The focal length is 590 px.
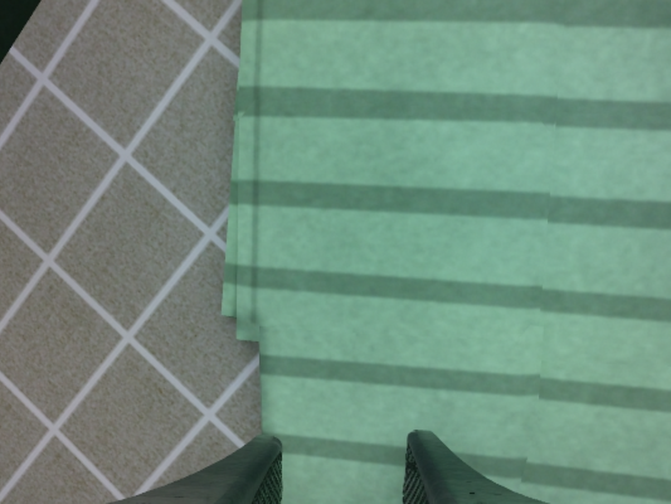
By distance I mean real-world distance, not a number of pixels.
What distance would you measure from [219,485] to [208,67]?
5.22 inches

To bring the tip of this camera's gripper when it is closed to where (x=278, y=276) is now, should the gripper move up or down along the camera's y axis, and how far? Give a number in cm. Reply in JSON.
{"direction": "up", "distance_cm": 4.6}

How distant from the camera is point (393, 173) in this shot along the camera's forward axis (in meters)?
0.168

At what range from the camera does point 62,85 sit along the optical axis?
0.199 m

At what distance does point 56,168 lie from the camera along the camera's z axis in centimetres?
20.4

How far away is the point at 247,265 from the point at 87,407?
0.085 m

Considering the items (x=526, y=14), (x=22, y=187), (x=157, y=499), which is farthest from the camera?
(x=22, y=187)

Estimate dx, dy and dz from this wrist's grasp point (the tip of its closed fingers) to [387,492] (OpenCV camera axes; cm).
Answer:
(1.4, 2.1, 4.2)

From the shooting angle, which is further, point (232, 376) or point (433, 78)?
point (232, 376)

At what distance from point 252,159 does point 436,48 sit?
62mm

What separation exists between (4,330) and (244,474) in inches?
5.94

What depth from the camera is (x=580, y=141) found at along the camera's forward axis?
158 millimetres

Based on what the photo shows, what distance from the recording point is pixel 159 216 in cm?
19.7

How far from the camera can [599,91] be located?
155mm

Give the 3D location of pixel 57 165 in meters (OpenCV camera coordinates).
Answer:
(-0.094, -0.029, 0.203)

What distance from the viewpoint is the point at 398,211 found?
16.9 centimetres

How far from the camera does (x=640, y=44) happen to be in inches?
5.98

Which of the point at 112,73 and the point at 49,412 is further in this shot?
the point at 49,412

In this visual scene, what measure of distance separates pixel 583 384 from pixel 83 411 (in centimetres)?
16.8

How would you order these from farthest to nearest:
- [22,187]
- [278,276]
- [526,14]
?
1. [22,187]
2. [278,276]
3. [526,14]

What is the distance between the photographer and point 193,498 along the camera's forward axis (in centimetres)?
9.1

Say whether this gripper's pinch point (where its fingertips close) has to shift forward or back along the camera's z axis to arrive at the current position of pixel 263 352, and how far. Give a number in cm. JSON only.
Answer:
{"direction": "forward", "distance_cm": 4.3}

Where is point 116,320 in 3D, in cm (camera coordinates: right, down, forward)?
(-7.5, 2.4, 20.5)

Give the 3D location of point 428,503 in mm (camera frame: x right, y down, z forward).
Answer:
(17, 46, 107)

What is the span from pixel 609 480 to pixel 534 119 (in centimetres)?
10.5

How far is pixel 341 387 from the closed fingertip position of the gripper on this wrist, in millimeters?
41

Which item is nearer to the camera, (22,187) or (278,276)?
(278,276)
